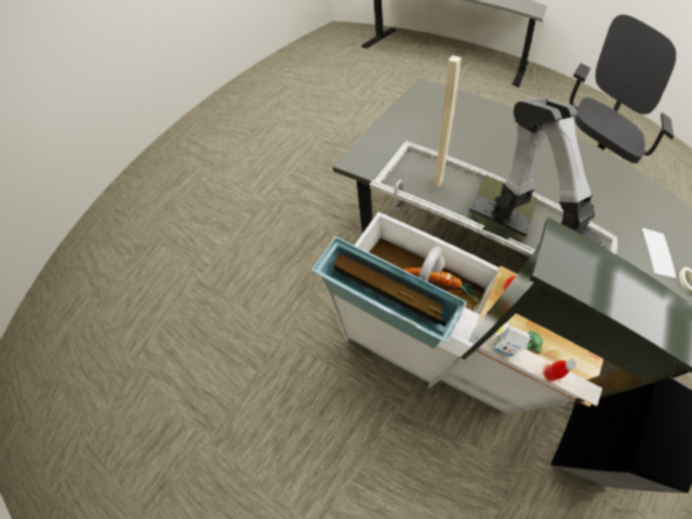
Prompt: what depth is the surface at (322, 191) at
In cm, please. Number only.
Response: 176.1

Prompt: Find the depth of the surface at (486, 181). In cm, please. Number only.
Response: 96.2

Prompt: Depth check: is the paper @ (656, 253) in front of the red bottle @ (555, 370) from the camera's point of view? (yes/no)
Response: no

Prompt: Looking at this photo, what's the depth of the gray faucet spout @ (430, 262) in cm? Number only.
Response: 60.3

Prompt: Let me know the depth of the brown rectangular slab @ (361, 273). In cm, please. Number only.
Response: 66.5

